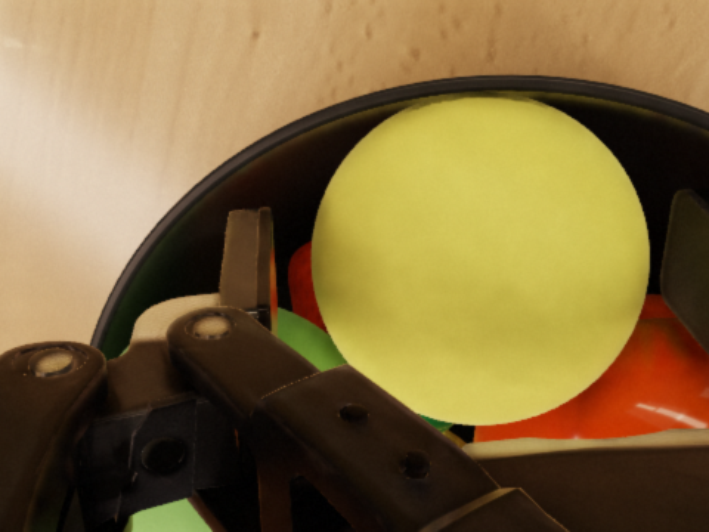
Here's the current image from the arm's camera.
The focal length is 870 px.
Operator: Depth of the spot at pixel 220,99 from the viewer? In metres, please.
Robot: 0.22 metres
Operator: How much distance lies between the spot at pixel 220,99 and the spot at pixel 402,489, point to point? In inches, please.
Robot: 6 inches
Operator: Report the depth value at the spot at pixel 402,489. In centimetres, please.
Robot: 8 centimetres
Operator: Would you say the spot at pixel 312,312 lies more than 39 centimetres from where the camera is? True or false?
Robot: false
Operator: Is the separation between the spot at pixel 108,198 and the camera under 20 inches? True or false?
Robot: true
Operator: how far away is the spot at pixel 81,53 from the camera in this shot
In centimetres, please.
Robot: 22 centimetres
